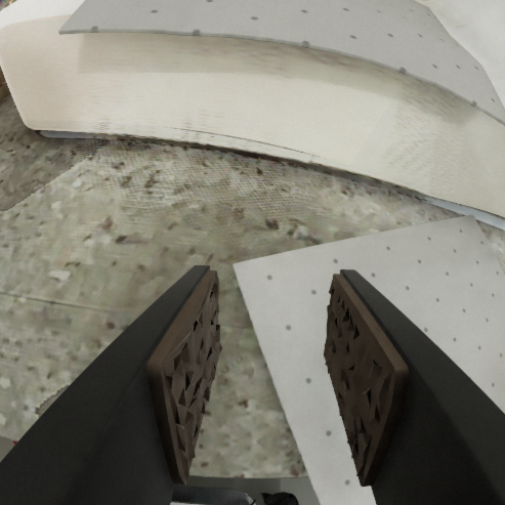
| sideways alignment to the point at (308, 71) | 0.014 metres to the right. |
| vertical aim offset for the point at (222, 44), gripper frame | 0.089 metres up. |
| the point at (222, 44) side relative to gripper (left/right) | Left. |
| depth at the point at (402, 261) | 0.151 metres. |
| fingertip-to-point at (402, 261) lateral offset | 0.064 metres to the right. |
| the point at (308, 71) depth estimate | 0.102 metres. |
